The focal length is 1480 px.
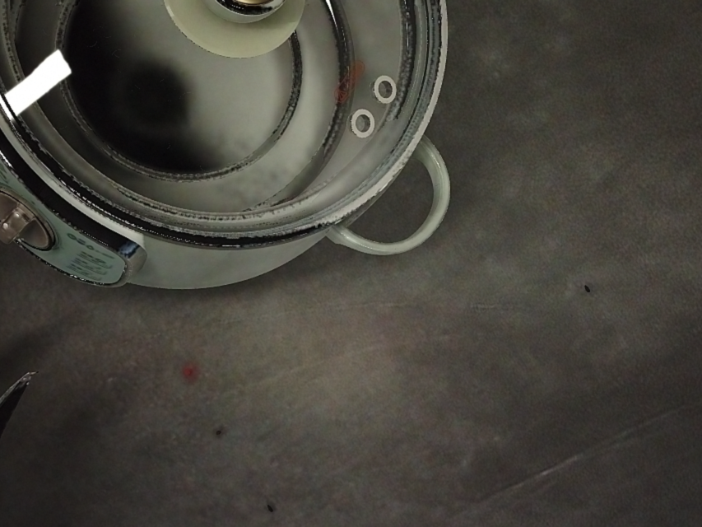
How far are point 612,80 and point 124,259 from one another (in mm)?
377

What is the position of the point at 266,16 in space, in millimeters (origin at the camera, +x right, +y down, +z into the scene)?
(-39, -113, 676)

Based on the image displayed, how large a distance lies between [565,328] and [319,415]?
16.7 cm

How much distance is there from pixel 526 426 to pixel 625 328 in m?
0.09

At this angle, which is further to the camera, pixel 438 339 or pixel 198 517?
pixel 438 339

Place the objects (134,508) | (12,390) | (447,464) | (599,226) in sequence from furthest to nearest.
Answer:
1. (599,226)
2. (447,464)
3. (134,508)
4. (12,390)

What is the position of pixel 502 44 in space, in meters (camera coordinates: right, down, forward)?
(0.094, -0.136, 0.919)

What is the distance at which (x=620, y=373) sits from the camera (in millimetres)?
909

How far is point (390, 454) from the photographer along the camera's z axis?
853 mm

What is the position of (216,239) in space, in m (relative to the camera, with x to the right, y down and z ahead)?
(-0.063, -0.011, 0.692)

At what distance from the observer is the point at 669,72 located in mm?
956

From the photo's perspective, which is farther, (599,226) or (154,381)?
(599,226)

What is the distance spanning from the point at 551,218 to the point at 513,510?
7.08 inches

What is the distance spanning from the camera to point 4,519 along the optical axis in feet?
2.55

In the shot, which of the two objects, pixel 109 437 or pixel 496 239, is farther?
pixel 496 239

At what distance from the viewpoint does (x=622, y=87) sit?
942mm

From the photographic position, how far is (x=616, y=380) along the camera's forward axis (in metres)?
0.91

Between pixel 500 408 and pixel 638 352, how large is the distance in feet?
0.33

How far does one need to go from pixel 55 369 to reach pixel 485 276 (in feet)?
0.86

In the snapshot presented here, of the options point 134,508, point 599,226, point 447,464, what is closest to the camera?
point 134,508

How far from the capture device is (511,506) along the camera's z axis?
872mm

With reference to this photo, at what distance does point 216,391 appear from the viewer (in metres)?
0.82

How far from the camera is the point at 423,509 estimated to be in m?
0.85
